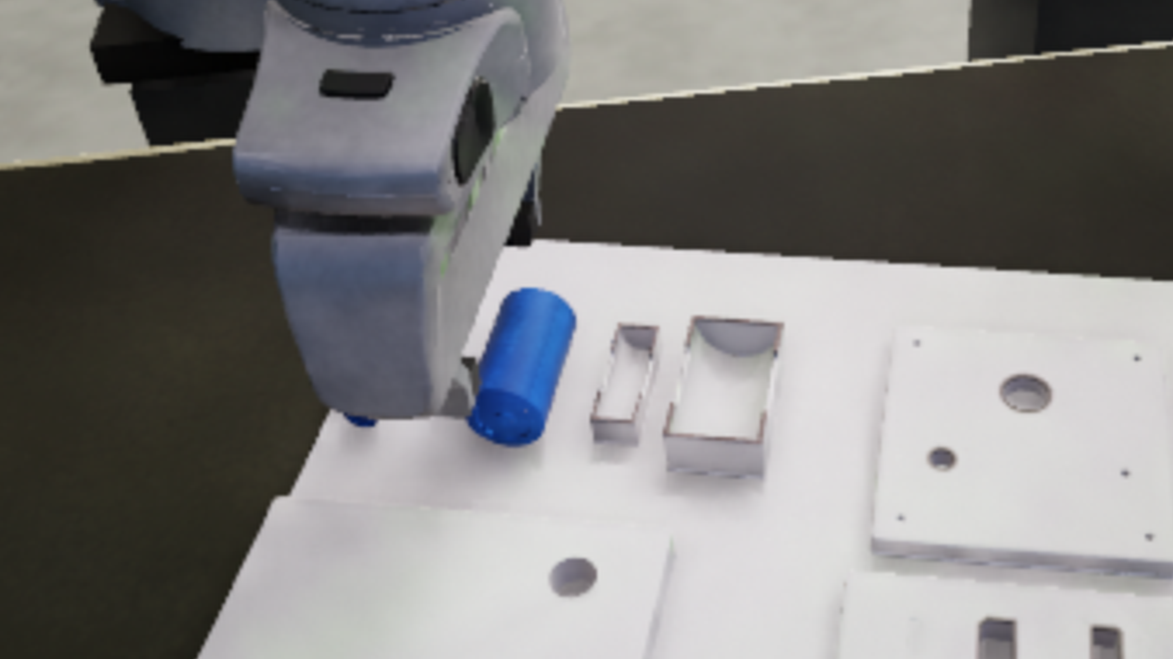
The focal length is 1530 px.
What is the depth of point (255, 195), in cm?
44.3
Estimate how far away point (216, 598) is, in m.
0.563
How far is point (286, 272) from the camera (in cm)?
45.2
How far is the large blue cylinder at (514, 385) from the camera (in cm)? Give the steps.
Real span: about 6.4 cm
Endpoints: (497, 443), (544, 291)
Span in the image = sqrt((544 - 497)^2 + (443 - 291)^2) = 159 px
Distance from the camera = focal length * real span / span in the image = 1530 * 6.4 / 159 = 61.6 cm
